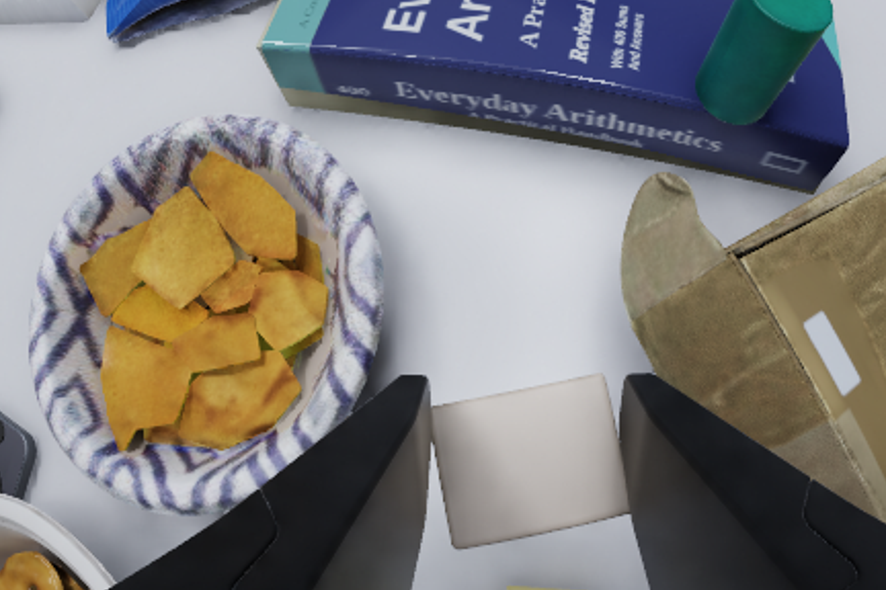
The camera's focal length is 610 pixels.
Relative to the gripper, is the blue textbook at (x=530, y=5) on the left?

No

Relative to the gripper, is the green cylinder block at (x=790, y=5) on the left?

No

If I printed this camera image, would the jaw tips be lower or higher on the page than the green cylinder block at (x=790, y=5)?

Lower

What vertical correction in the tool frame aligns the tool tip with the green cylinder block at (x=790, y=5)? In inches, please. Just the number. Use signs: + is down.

-2.7

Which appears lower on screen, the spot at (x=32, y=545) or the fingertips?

The spot at (x=32, y=545)

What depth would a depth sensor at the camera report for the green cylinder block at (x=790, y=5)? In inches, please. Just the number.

6.2

